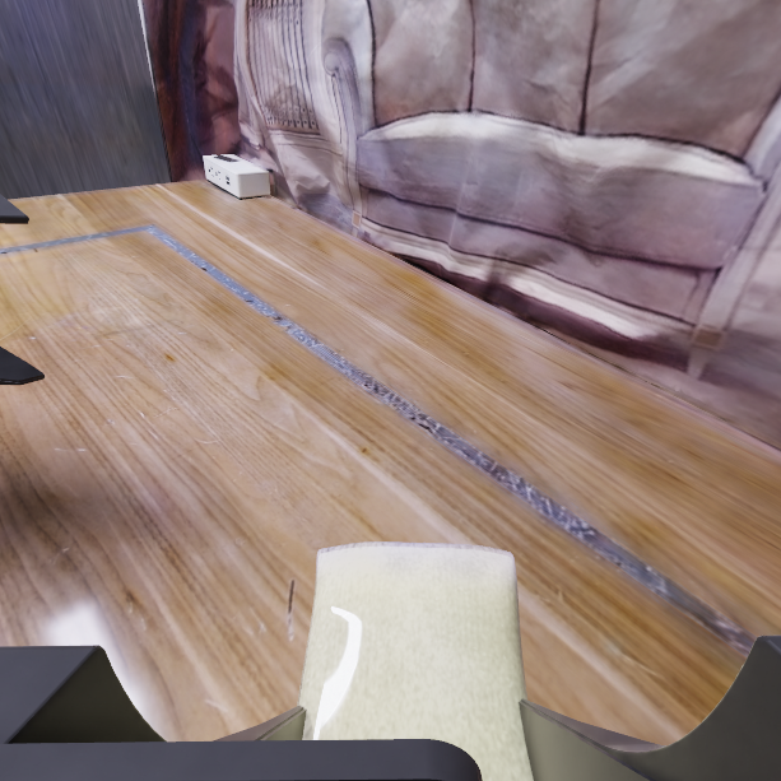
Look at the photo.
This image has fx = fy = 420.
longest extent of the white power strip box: 15.2 centimeters
